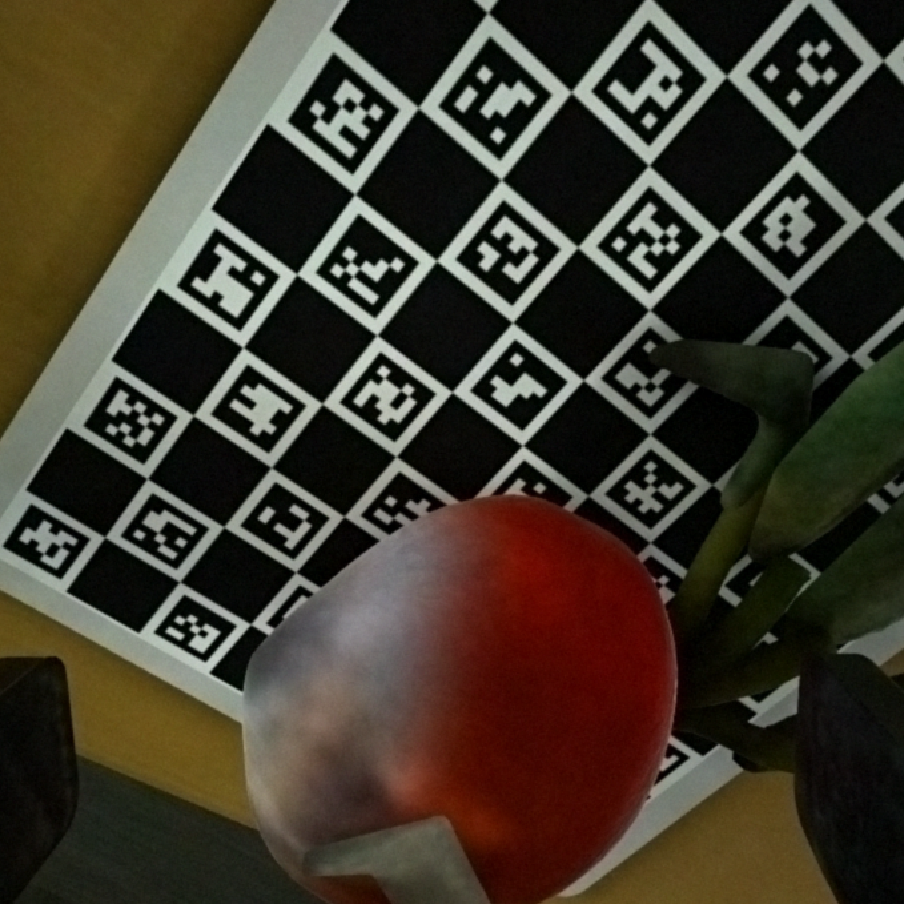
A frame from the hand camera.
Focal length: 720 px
Query: How much does the wrist need to advance for the fingertips to be even with the radish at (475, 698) in centimetres? Digits only.
Result: 0.7
Query: In the wrist camera image, what side-to-side and up-down translation aligns the tool tip with the radish in centimetres?
Result: right 0.4; down 0.8
Query: For the fingers to point straight at the surface at (533, 678), how much horizontal and vertical travel is needed in centimetres?
Result: right 1.3; down 0.5
Query: fingertips to the surface at (599, 667), forward component along the approach axis only in centimetres? Digits only.
Result: 1.2
Query: How far ahead, along the approach direction, is the surface at (533, 678) from the gripper fingers in centimetres? Digits only.
Result: 0.8
Query: By how much, and which way, is the surface at (599, 667) off to the side of the gripper in centimetres?
Result: right 2.3
